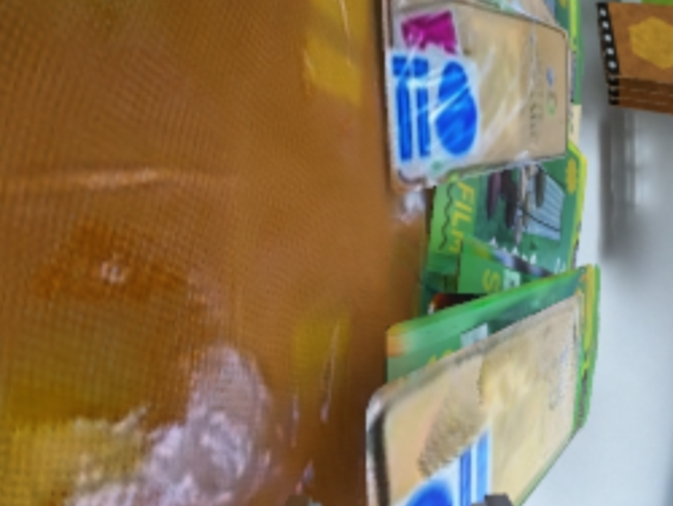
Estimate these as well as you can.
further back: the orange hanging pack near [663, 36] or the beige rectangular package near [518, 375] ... the orange hanging pack
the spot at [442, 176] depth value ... 0.182 m
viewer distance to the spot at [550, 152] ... 0.256 m
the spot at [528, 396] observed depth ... 0.165 m
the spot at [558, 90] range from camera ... 0.255 m
